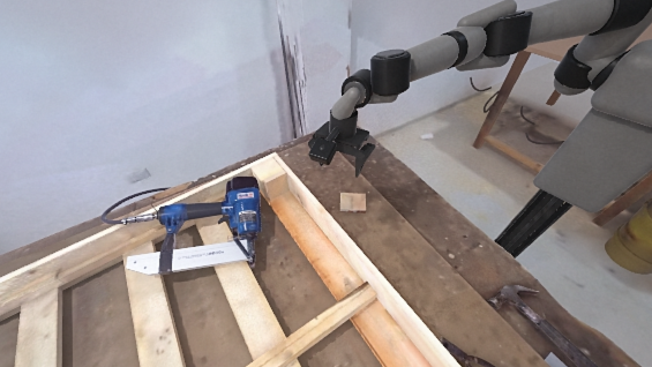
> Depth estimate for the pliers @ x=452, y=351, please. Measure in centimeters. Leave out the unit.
59.3
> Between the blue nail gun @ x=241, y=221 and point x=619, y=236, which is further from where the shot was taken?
point x=619, y=236
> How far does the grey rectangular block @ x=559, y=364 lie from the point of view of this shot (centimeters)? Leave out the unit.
59.3
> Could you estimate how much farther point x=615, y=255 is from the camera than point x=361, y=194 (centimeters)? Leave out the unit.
70.2
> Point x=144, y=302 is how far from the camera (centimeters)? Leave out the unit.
64.8
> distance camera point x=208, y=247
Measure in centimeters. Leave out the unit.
69.8
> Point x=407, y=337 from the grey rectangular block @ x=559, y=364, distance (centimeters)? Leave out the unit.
33.4
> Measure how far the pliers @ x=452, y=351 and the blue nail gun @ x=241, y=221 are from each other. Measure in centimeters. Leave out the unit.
60.7
